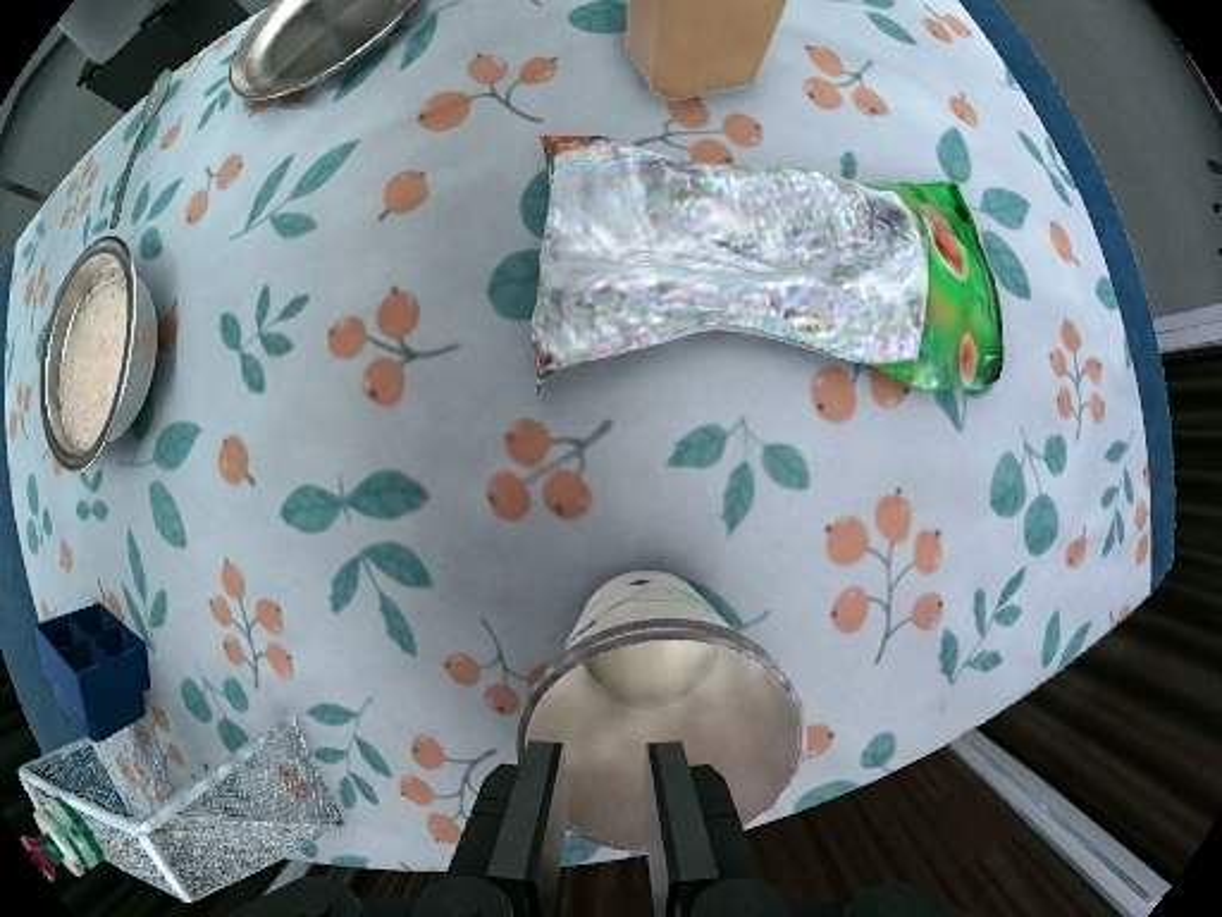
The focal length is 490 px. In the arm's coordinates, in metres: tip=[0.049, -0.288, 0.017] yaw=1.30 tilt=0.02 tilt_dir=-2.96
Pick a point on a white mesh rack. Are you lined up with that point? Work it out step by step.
White mesh rack: pixel (196, 786)
Where the gripper would land: (610, 620)
Offset right in the picture ≈ -0.165 m
Offset up in the picture ≈ -0.067 m
Picture right, in the arm's axes = (cos(yaw), sin(yaw)) = (cos(1.30), sin(1.30)) = (0.267, 0.964)
Picture up, in the arm's axes = (-sin(yaw), cos(yaw)) = (-0.964, 0.267)
Move = offset right · picture right + offset up · picture up = -0.165 · (0.267, 0.964) + (-0.067) · (-0.964, 0.267) = (0.021, -0.177) m
Goal = tip + move = (0.049, -0.288) + (0.021, -0.177) = (0.070, -0.465) m
Length of the move = √(0.021² + (-0.177)²) = 0.178 m
Lined up (within 0.02 m)? 0.178 ≥ 0.02, so no
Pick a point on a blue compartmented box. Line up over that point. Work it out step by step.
Blue compartmented box: pixel (110, 667)
Where the gripper would land: (610, 620)
Offset right in the picture ≈ -0.298 m
Offset up in the picture ≈ -0.062 m
Picture right, in the arm's axes = (cos(yaw), sin(yaw)) = (cos(1.30), sin(1.30)) = (0.267, 0.964)
Picture up, in the arm's axes = (-sin(yaw), cos(yaw)) = (-0.964, 0.267)
Move = offset right · picture right + offset up · picture up = -0.298 · (0.267, 0.964) + (-0.062) · (-0.964, 0.267) = (-0.020, -0.304) m
Goal = tip + move = (0.049, -0.288) + (-0.020, -0.304) = (0.029, -0.592) m
Length of the move = √((-0.020)² + (-0.304)²) = 0.305 m
Lined up before the move (within 0.02 m)? 0.305 ≥ 0.02, so no
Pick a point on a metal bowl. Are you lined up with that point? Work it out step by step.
Metal bowl: pixel (72, 462)
Where the gripper would land: (610, 620)
Offset right in the picture ≈ -0.301 m
Offset up in the picture ≈ 0.061 m
Picture right, in the arm's axes = (cos(yaw), sin(yaw)) = (cos(1.30), sin(1.30)) = (0.267, 0.964)
Picture up, in the arm's axes = (-sin(yaw), cos(yaw)) = (-0.964, 0.267)
Move = offset right · picture right + offset up · picture up = -0.301 · (0.267, 0.964) + 0.061 · (-0.964, 0.267) = (-0.139, -0.274) m
Goal = tip + move = (0.049, -0.288) + (-0.139, -0.274) = (-0.090, -0.562) m
Length of the move = √((-0.139)² + (-0.274)²) = 0.307 m
Lined up (within 0.02 m)? 0.307 ≥ 0.02, so no
